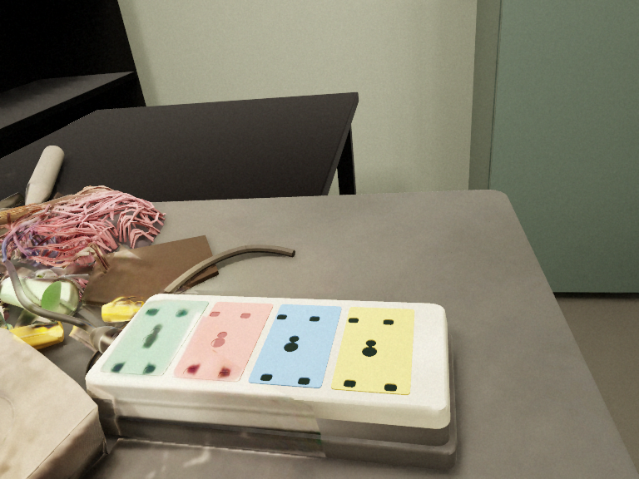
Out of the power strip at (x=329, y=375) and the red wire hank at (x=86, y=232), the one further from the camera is the red wire hank.
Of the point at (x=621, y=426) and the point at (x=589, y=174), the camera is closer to the point at (x=621, y=426).
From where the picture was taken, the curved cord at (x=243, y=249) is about 447 millimetres away.
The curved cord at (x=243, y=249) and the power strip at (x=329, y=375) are 211 millimetres apart.
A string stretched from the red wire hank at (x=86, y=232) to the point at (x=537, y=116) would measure 1124 millimetres.
